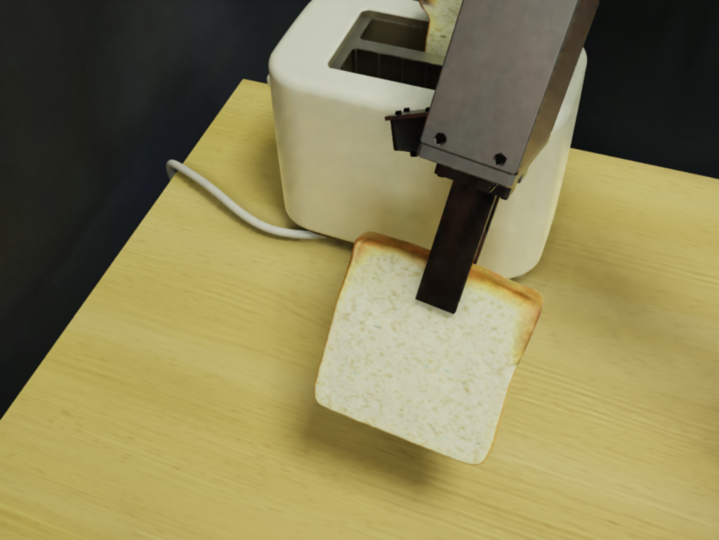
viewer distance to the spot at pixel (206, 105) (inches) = 34.7
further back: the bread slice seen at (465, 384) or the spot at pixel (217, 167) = spot at pixel (217, 167)
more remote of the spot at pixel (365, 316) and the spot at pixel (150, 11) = spot at pixel (150, 11)
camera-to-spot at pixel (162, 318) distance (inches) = 25.7
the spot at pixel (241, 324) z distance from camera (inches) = 25.4
